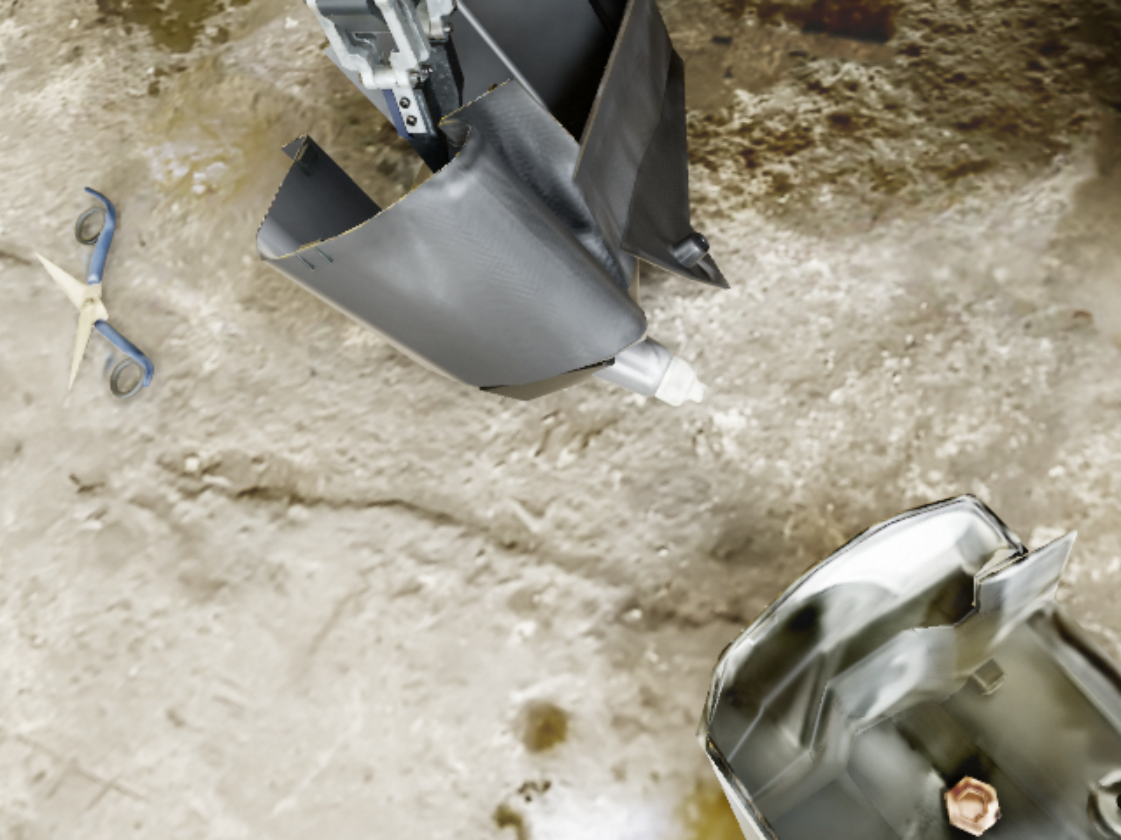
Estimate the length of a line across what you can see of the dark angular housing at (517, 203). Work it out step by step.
Actual size ~ 23.1 cm
Opposite edges: (271, 203), (690, 203)
Size in pixels = 690 - 271 = 419 px
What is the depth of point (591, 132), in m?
0.576
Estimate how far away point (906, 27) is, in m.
0.757
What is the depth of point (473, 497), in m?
0.672
